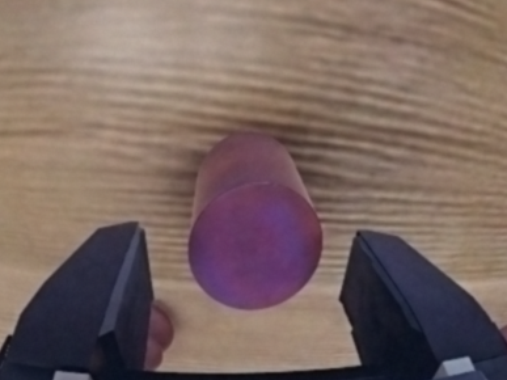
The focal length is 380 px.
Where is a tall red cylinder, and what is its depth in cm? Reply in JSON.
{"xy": [274, 253], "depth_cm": 9.8}
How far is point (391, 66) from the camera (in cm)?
11.3
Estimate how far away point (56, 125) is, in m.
0.122
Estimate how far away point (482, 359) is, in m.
0.047
